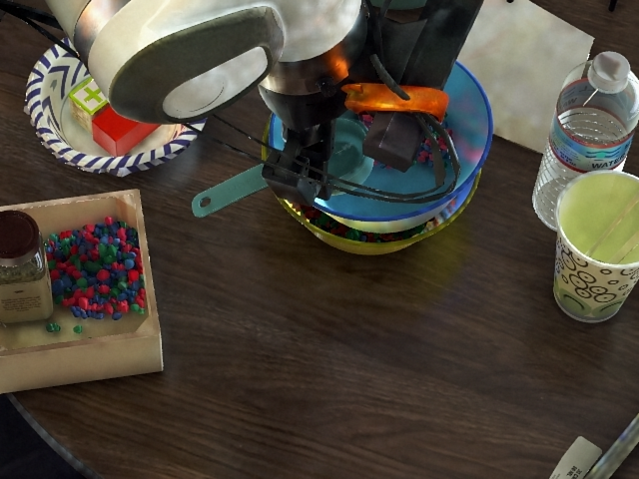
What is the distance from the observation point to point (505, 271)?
1.516 metres

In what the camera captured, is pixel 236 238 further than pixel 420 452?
Yes

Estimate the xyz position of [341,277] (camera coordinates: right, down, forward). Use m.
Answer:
(0.018, 0.031, 1.506)

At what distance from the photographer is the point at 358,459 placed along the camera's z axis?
142.4 cm

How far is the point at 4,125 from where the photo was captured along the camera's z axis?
156.8 centimetres

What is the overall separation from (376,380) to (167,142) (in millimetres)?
276

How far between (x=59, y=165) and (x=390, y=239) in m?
0.284

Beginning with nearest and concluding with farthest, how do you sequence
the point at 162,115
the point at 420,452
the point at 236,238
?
the point at 162,115
the point at 420,452
the point at 236,238

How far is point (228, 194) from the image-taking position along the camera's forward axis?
1387 millimetres

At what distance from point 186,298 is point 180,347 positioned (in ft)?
0.145

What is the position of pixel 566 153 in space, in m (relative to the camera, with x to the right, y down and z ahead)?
(0.191, -0.067, 1.440)

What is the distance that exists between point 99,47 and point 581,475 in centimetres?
55.3

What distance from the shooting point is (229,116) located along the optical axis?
1583mm

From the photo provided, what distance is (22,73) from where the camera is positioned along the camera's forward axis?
1.596 metres

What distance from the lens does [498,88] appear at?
1.592m

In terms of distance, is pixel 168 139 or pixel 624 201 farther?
pixel 168 139

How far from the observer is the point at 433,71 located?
1203 millimetres
